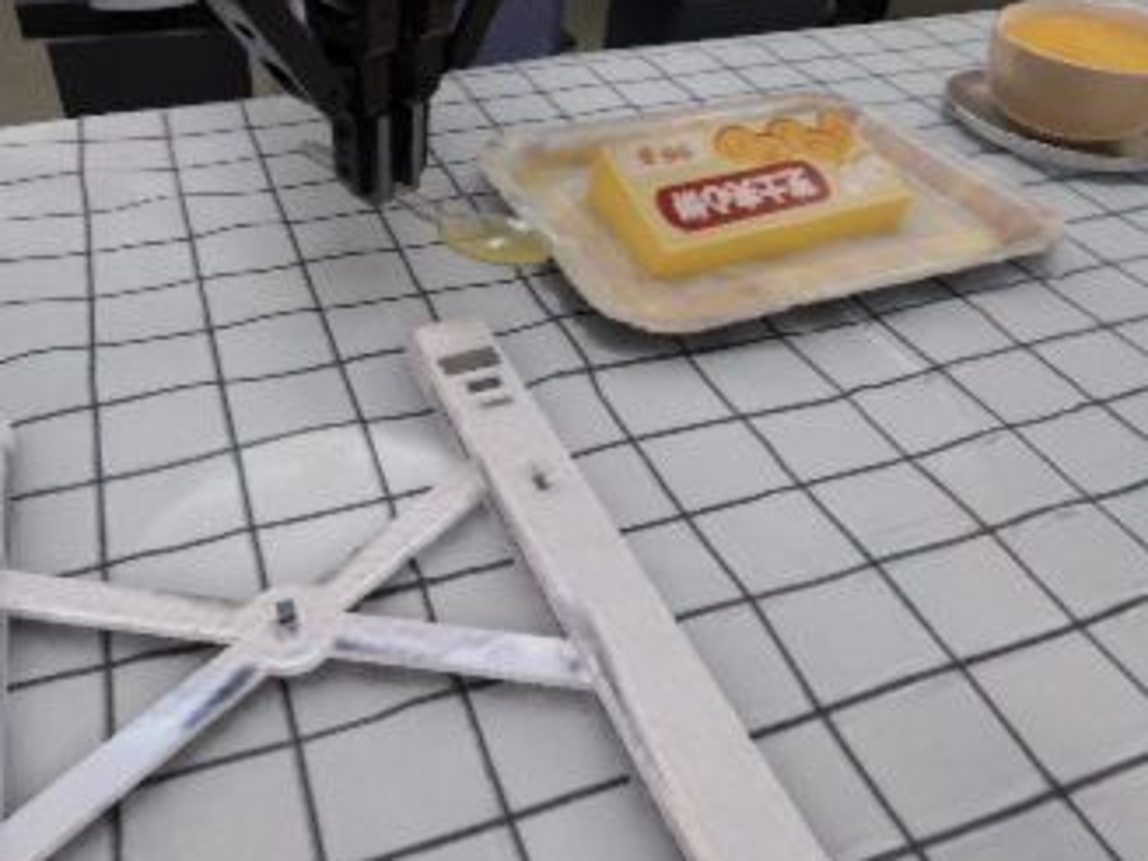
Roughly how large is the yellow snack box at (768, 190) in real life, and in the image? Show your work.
Physical span ≈ 15.2 cm
Endpoints: (601, 216), (892, 171)
Apparent span = √((892 − 601)² + (216 − 171)²) = 294 px
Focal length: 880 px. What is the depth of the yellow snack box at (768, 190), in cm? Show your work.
Distance from the camera = focal length × physical span / apparent span = 880 × 15.2 / 294 = 45.5 cm
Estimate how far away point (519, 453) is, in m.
0.297
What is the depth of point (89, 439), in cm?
32.3
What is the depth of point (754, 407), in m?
0.346
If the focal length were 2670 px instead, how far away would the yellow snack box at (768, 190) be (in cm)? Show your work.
Distance from the camera = focal length × physical span / apparent span = 2670 × 15.2 / 294 = 138.0 cm
